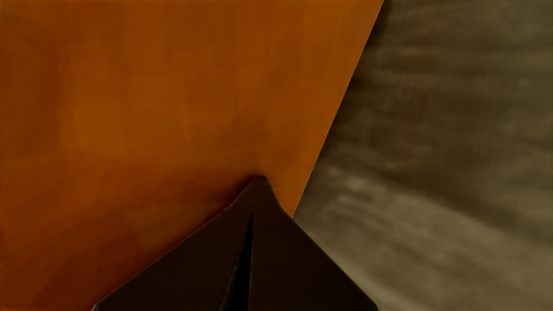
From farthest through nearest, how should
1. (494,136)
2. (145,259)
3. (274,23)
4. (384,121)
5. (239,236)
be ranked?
(384,121)
(494,136)
(274,23)
(145,259)
(239,236)

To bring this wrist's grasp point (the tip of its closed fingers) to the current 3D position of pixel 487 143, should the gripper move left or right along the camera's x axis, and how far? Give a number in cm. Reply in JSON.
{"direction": "right", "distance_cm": 10.9}

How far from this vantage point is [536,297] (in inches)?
4.54

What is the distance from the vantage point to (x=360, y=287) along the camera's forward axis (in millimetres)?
156

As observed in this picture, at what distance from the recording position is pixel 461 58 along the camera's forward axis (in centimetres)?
15.5

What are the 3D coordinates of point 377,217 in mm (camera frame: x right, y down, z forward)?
(57, 35, 160)

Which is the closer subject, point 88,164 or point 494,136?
point 88,164

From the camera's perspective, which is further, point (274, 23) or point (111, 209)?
point (274, 23)

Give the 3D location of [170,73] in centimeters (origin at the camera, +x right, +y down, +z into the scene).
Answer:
(-2.9, -2.3, 7.8)

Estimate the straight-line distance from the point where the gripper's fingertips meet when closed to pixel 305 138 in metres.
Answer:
0.035

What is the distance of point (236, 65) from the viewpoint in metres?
0.096

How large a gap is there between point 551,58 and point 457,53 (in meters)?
0.039

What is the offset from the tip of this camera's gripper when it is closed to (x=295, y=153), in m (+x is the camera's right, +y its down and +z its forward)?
(0.015, -0.014, 0.015)

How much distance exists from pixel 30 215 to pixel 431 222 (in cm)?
15.7

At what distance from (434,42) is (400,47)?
19 mm

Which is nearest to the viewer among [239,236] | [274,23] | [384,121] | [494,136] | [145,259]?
[239,236]

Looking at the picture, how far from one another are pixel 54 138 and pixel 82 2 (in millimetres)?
30

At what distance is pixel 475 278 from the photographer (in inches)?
5.04

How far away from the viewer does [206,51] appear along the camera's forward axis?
0.282 ft

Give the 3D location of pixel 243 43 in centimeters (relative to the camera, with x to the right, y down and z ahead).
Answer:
(-1.1, -3.8, 9.6)

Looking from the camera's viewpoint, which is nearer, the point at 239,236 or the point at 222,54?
the point at 239,236

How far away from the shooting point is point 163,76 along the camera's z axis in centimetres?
7.7

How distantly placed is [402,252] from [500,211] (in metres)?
0.048

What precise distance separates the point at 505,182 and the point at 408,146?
46 millimetres

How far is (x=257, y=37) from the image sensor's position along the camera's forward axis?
0.100 m

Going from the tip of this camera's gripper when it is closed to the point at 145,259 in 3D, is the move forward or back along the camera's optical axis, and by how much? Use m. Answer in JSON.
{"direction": "back", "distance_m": 0.034}

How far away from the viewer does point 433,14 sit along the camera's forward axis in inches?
6.73
